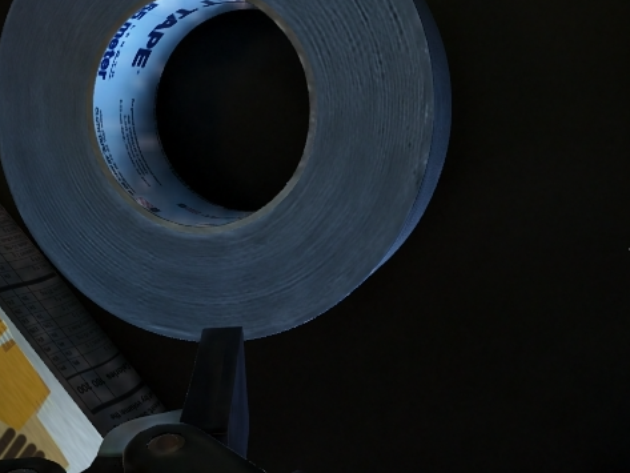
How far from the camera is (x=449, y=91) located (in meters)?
0.289

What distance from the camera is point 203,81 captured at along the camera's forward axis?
320mm

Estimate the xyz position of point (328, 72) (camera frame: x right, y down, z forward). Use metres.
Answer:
(0.004, -0.051, 0.257)

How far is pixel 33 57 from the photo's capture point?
0.931 ft

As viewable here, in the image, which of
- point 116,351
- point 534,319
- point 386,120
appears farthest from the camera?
point 116,351

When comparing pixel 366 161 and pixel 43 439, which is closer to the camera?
pixel 366 161

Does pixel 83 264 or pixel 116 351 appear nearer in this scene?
pixel 83 264

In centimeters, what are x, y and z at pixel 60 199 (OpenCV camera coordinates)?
(-8.8, -1.3, 28.9)

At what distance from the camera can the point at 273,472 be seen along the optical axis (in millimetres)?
334

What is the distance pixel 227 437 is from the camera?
120 millimetres

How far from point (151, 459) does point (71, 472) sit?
21.7 cm

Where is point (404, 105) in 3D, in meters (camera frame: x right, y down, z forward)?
(0.027, -0.040, 0.252)

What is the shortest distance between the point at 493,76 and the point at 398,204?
0.223 feet

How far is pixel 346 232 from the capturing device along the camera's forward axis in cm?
26.3

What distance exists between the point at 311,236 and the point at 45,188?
0.097m

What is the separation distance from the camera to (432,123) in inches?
9.88

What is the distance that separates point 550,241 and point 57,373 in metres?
0.184

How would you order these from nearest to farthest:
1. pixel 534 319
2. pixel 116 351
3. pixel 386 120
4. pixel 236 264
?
pixel 386 120 → pixel 236 264 → pixel 534 319 → pixel 116 351

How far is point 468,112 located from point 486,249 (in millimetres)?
49

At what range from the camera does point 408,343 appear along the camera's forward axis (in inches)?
12.29

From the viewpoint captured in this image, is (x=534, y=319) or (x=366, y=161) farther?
(x=534, y=319)

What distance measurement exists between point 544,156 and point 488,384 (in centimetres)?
8.5

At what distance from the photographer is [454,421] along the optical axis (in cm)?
31.1
